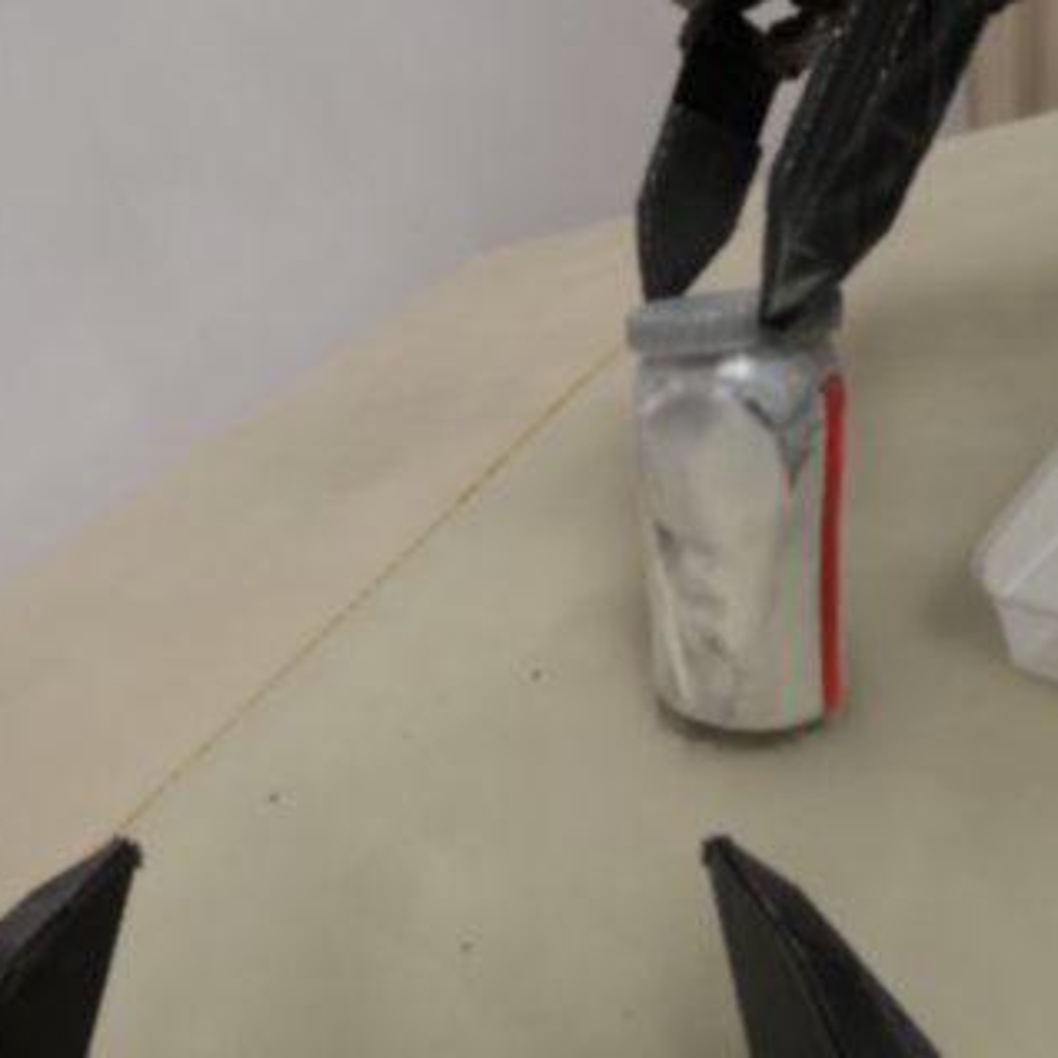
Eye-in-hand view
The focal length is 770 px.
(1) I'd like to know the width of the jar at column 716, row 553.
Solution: Maybe 47 millimetres.
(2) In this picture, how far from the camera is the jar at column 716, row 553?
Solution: Depth: 190 millimetres.
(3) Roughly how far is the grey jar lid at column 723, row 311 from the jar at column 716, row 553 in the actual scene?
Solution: 58 millimetres
